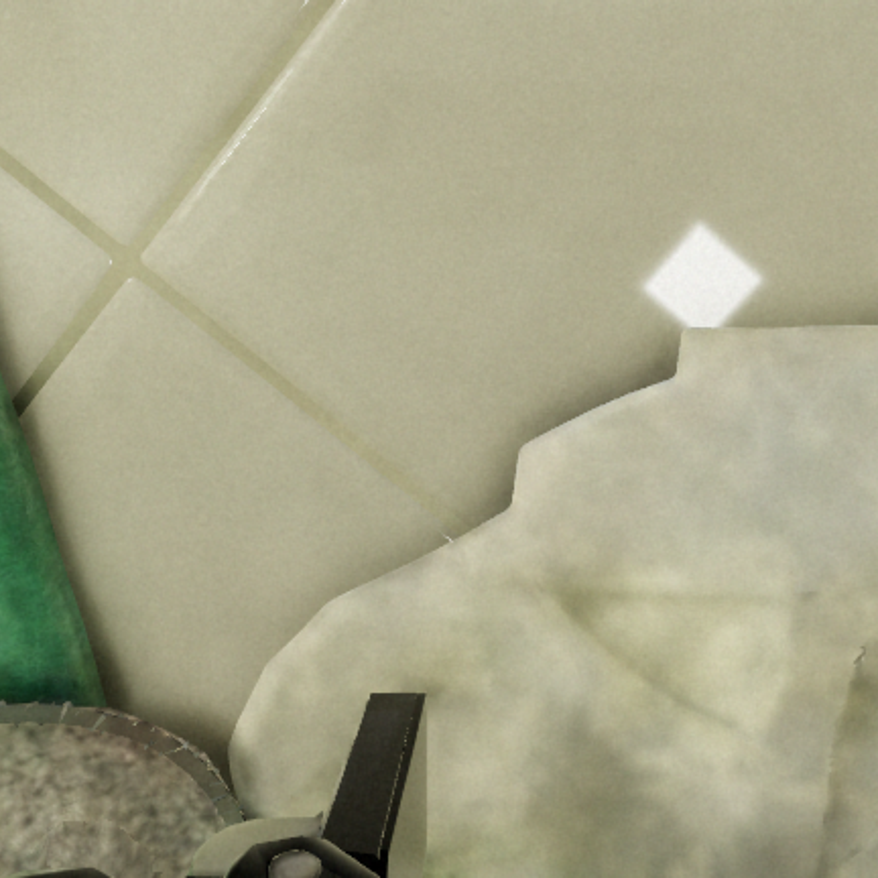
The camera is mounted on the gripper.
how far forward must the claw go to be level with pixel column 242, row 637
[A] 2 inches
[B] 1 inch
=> [B]
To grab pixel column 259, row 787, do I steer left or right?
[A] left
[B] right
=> [A]
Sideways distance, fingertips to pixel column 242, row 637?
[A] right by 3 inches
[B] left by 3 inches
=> [B]
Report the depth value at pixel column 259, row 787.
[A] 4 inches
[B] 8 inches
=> [B]
